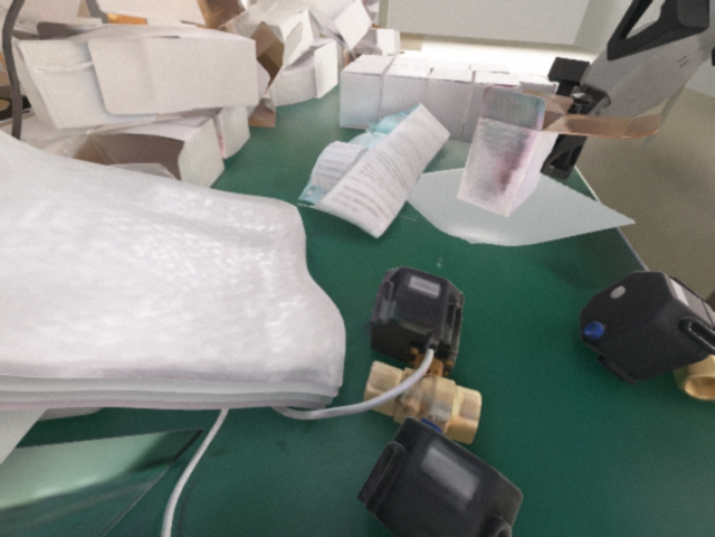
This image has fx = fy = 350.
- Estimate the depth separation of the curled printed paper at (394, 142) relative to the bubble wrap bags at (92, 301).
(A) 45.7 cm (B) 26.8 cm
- (B) 26.8 cm
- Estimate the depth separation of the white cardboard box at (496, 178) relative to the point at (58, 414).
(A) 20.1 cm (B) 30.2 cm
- (A) 20.1 cm
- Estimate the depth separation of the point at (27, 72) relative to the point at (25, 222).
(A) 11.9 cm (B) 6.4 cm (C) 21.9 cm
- (A) 11.9 cm
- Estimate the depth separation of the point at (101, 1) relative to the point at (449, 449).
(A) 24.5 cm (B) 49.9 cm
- (A) 24.5 cm
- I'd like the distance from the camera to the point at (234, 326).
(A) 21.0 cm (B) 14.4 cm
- (A) 21.0 cm
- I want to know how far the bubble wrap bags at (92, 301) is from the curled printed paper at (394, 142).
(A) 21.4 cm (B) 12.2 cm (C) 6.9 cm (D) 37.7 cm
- (D) 37.7 cm
